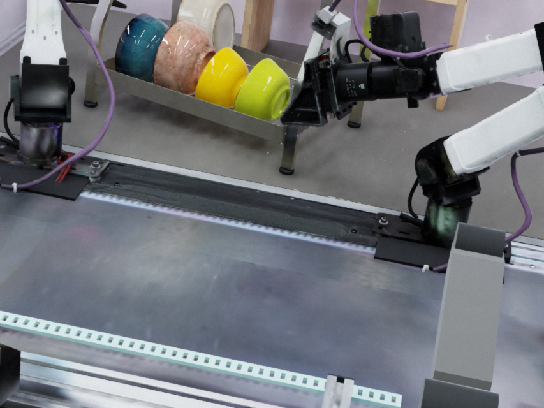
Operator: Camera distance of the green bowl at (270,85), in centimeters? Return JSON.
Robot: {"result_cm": 181}
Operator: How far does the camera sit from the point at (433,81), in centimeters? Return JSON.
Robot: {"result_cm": 157}
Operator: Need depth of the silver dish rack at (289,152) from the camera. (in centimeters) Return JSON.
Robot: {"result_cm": 179}
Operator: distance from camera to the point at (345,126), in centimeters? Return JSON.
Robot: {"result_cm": 202}
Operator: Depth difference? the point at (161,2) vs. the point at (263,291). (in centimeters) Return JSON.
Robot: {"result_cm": 96}
